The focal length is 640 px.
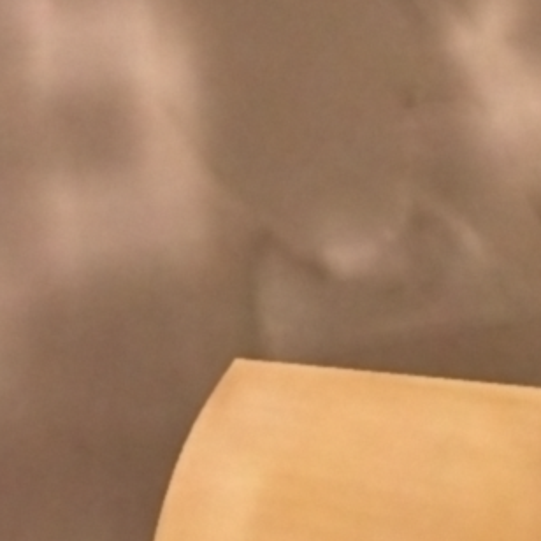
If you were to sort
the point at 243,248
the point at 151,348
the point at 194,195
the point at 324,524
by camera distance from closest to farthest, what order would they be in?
1. the point at 324,524
2. the point at 151,348
3. the point at 243,248
4. the point at 194,195

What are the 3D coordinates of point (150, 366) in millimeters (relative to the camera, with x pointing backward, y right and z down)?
(-233, -42, 33)

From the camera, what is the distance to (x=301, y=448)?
0.119 meters

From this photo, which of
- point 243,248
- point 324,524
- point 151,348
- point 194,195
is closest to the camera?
point 324,524

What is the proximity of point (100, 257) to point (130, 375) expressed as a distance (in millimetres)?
58

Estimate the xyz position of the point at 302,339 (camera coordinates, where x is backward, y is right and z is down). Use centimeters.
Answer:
(-23.6, 1.2, 2.5)

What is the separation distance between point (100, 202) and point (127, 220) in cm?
1.7

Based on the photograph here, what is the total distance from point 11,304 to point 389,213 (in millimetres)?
156

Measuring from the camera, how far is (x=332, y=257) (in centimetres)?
25.9

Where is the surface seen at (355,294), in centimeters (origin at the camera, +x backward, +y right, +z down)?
(-24.7, 3.3, 0.9)

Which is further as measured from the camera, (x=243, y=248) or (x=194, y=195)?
(x=194, y=195)

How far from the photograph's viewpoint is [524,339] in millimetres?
231

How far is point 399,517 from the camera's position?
11.0 cm

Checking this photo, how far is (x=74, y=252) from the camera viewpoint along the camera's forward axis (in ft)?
0.879

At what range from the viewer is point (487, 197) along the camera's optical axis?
0.276 metres

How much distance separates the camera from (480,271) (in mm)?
251

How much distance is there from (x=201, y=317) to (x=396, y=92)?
0.167 m

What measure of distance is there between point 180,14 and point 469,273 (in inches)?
9.75

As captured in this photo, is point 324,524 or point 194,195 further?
point 194,195

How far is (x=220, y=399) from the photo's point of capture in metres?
0.126

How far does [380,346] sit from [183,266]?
0.085m

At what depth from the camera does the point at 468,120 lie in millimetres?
310
